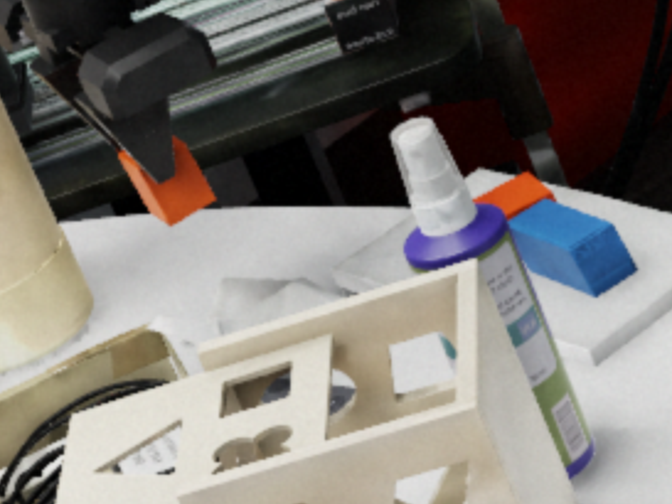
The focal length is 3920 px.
<question>Need the farther of the point at (542, 158) and the point at (193, 320) from the camera.</question>
<answer>point at (542, 158)</answer>
<question>Which is farther away in this picture, the point at (631, 338) or the point at (380, 20)?</question>
<answer>point at (380, 20)</answer>
<question>Which sits closer to the camera, the point at (212, 306) or the point at (432, 315), in this frame?</question>
<answer>point at (432, 315)</answer>
<question>The point at (1, 286) is less than 1.6m from camera, true? True or false?</question>
<answer>False</answer>
<question>What distance separates the point at (542, 158) from the point at (380, 20)? In m, please.</question>
<answer>0.15</answer>
<question>What distance separates the point at (212, 306) from the point at (432, 315)? In m, please.</question>
<answer>0.36</answer>
<question>Distance between the point at (193, 320) and the point at (1, 286) please
In m, please.</question>
<answer>0.14</answer>
